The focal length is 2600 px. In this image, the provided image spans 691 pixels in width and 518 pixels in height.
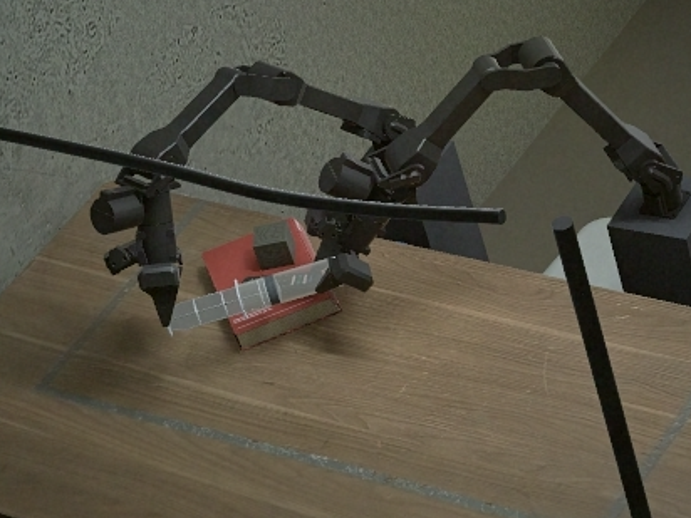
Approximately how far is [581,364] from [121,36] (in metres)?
1.12

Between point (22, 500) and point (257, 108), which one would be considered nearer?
point (22, 500)

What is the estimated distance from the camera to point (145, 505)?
3886 millimetres

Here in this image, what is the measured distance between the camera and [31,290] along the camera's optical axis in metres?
4.36

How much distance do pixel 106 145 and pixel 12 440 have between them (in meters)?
0.68

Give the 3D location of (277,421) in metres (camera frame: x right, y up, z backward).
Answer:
(-0.103, -0.247, -3.952)

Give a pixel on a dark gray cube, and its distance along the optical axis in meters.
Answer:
(279, 233), 4.156 meters

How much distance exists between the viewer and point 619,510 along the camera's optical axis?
11.891 ft

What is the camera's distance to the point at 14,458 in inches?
159.29

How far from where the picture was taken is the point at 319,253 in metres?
4.03

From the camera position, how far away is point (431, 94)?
211.51 inches

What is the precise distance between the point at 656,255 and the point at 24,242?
1.08 meters

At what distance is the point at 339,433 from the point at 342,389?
9.6 cm

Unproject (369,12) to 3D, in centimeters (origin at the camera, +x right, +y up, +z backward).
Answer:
(4.8, 48.6, -512.9)

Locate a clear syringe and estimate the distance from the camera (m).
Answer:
(238, 299), 3.994 m

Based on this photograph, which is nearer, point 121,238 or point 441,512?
point 441,512

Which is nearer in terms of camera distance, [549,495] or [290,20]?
[549,495]

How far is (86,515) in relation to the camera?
3.90m

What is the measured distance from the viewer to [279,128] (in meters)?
4.96
